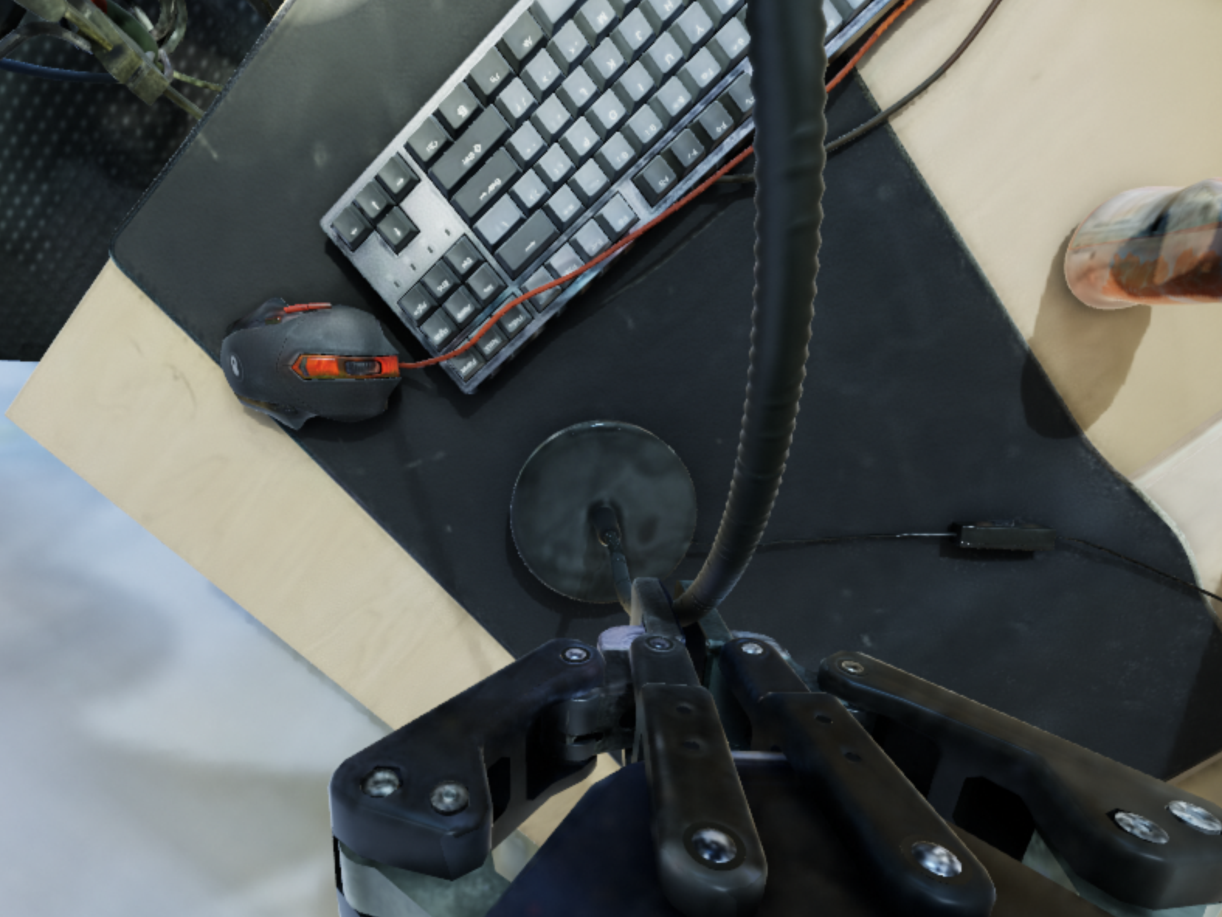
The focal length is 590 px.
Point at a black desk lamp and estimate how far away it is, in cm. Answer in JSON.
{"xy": [783, 273], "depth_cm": 6.5}
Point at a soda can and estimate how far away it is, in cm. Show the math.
Pixel: (1109, 258)
Edges: (1194, 184), (1221, 303)
Size in pixels = sqrt((1221 - 1194)**2 + (303 - 184)**2) = 122 px
Actual size ~ 6.3 cm
Distance from the camera = focal length * actual size / size in pixels = 590 * 6.3 / 122 = 30.5 cm
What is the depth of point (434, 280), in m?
0.34
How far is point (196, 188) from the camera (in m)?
0.36
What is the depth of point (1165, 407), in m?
0.39
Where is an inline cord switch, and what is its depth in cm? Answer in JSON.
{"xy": [1002, 529], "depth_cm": 39.1}
